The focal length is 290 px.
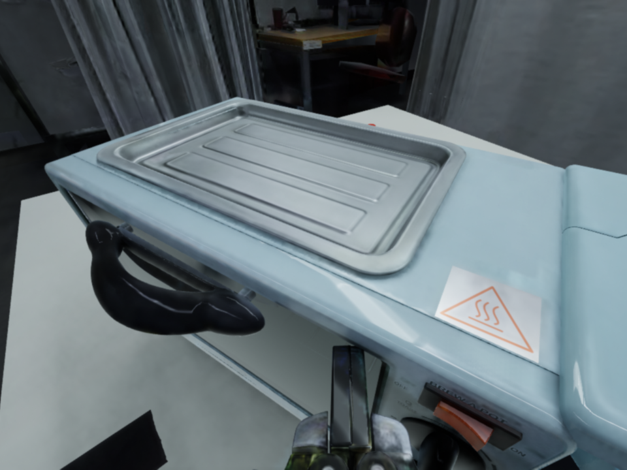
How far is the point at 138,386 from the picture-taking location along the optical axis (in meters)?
0.300

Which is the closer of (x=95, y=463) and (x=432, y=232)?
(x=432, y=232)

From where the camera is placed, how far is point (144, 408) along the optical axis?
0.932 feet

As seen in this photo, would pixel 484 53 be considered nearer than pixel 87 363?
No

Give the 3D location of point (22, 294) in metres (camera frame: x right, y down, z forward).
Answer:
(-0.360, 0.074, 0.400)

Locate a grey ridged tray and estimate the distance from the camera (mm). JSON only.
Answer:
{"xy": [380, 222], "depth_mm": 161}

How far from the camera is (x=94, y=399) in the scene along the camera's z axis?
0.294 metres

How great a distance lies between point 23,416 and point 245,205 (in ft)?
0.997

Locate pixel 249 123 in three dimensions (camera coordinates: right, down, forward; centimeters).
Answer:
(-5.8, -10.7, 28.3)

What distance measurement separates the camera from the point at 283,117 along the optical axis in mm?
275

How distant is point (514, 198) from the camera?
0.159 metres

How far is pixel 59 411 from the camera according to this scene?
0.289 m

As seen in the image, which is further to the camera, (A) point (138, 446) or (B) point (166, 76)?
(B) point (166, 76)

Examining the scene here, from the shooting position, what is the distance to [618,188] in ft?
0.499

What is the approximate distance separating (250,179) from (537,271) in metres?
0.172

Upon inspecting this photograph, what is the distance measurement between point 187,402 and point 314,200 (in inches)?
9.35

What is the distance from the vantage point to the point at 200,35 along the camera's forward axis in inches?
61.56

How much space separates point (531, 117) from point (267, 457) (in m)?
1.047
